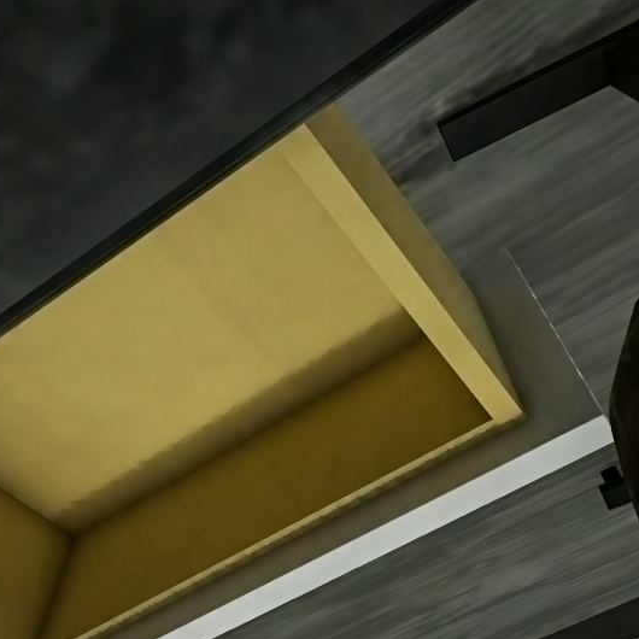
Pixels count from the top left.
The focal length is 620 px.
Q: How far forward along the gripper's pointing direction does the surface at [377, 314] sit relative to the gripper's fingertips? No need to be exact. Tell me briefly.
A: 8 inches in the pointing direction.
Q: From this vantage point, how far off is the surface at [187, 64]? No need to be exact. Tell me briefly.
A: Around 5 inches.
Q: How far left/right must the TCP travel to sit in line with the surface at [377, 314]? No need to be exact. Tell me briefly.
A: Estimate: 1 inch right.
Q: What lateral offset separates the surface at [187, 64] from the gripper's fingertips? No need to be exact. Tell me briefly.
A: Maybe 1 inch left.
